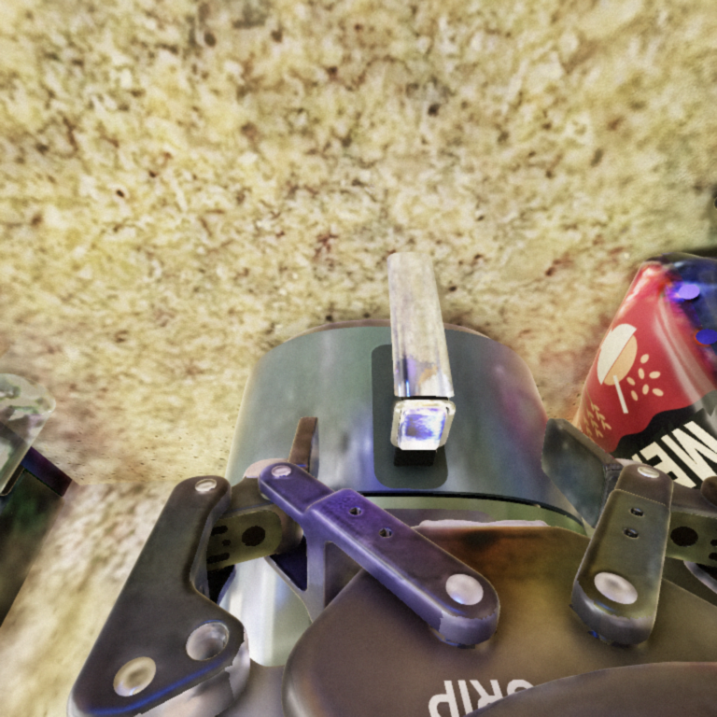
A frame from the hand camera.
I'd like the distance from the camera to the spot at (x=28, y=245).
Roughly 31.7 cm
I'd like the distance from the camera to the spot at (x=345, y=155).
Roughly 27.0 cm
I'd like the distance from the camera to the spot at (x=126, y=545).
Roughly 52.1 cm
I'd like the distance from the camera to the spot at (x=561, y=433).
Roughly 14.5 cm
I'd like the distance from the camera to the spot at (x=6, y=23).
Roughly 22.2 cm
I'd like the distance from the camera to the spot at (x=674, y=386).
Roughly 29.1 cm
